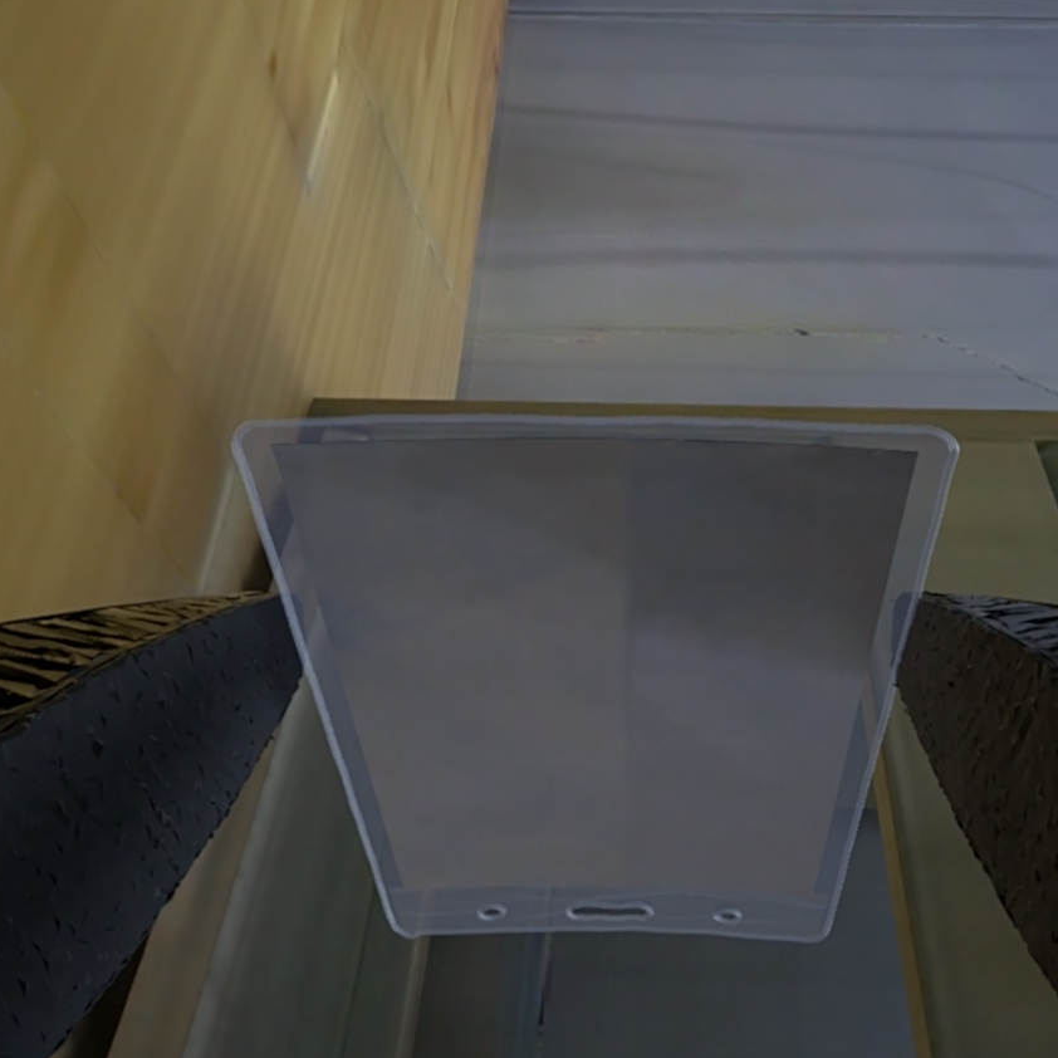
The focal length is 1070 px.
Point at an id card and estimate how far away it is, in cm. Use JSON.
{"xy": [605, 632], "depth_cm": 13.2}
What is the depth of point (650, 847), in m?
0.167
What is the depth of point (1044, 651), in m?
0.094
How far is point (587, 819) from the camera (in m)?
0.161
